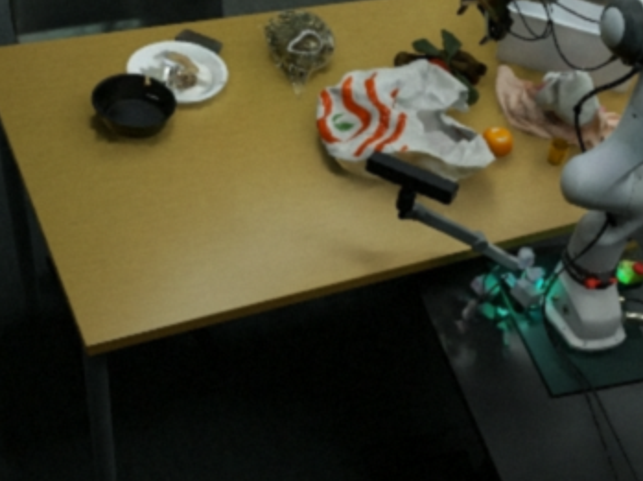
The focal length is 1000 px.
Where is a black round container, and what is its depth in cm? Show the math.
Location: (151, 117)
Edge pixels: (93, 105), (176, 105)
Size in the image = 176 − 93 = 83 px
True size ≈ 17.7 cm
Depth = focal length × true size ÷ size in the image = 1000 × 17.7 ÷ 83 = 213.3 cm
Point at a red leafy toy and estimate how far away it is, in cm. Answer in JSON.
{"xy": [454, 43], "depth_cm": 252.1}
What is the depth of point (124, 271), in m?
1.945
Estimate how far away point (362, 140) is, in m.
2.192
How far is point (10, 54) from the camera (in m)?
2.299
